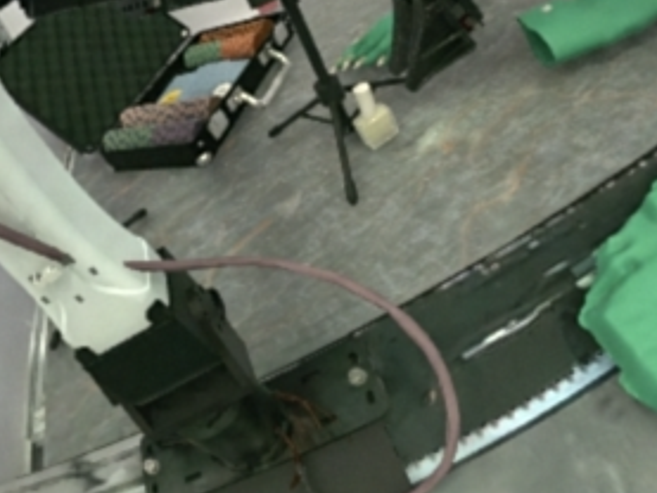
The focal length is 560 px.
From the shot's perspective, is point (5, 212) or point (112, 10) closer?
point (5, 212)

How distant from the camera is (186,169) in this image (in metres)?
0.679

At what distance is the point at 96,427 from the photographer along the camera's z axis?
468mm

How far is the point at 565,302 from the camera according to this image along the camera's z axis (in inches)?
14.25

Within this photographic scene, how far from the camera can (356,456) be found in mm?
352

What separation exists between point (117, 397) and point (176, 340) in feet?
0.226

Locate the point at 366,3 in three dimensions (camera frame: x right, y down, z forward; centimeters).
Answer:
(5.4, -36.4, 78.3)

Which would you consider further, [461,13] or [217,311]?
[461,13]

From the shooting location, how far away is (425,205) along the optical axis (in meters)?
0.479

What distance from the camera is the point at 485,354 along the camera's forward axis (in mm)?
367

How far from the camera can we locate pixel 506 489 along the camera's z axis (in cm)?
30.5

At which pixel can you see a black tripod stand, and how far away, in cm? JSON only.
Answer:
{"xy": [290, 1], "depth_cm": 45.9}

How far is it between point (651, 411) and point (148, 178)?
2.034ft

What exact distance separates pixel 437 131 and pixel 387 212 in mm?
106

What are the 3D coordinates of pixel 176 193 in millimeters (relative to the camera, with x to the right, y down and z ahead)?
(-182, -59, 653)

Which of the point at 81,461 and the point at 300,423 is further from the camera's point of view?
the point at 81,461

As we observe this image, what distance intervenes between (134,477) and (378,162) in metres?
0.366

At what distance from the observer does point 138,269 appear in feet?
0.930
